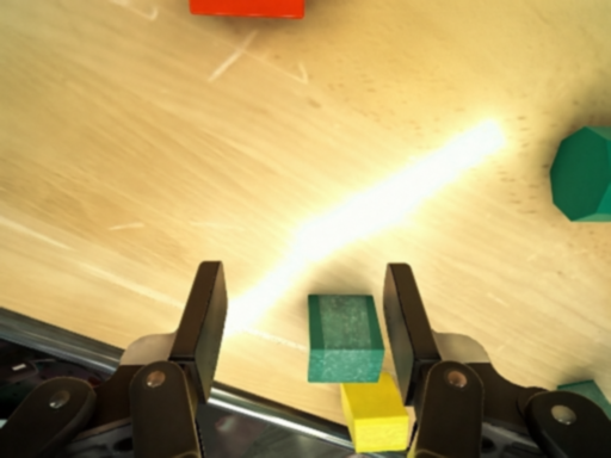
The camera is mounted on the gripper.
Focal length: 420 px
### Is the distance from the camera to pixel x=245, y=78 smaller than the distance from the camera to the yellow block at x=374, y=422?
yes

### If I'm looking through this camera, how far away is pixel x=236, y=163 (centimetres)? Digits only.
19

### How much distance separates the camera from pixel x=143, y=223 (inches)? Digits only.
8

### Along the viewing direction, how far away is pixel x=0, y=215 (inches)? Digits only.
8

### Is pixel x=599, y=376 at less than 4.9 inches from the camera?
no

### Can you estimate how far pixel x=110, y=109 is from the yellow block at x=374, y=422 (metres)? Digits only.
0.22

